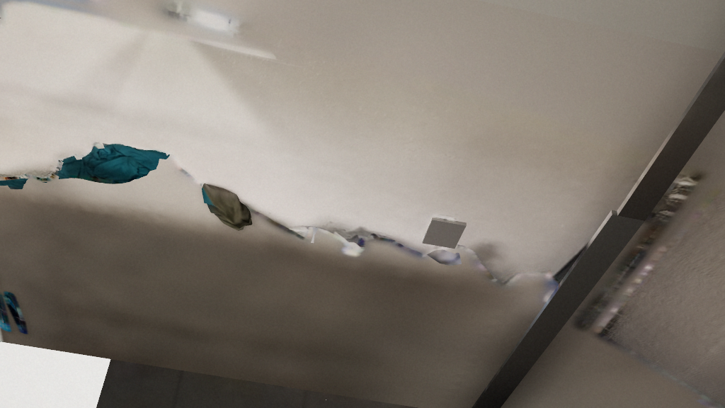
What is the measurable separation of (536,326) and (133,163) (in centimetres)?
130.3

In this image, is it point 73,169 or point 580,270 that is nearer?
point 73,169

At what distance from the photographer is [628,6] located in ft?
5.50

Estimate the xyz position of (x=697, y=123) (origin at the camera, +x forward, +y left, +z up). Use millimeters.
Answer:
(1886, -763, 183)

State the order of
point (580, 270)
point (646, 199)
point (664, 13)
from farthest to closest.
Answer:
1. point (580, 270)
2. point (646, 199)
3. point (664, 13)

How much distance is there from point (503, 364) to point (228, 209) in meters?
1.13

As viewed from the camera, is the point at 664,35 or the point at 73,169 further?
the point at 73,169

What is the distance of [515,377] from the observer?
9.256 ft

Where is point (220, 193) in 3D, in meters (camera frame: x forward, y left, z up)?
(2.190, 0.375, 0.029)

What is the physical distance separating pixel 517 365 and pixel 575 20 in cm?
139.8

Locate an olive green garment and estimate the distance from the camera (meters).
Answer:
(224, 202), 2.201 meters

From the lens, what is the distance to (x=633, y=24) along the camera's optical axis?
67.29 inches

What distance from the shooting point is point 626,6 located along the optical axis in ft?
5.50

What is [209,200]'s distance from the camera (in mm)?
2207

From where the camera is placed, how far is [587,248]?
7.417 feet

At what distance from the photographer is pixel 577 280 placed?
2371 mm

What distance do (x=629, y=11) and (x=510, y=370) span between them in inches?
57.27

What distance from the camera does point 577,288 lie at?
94.60 inches
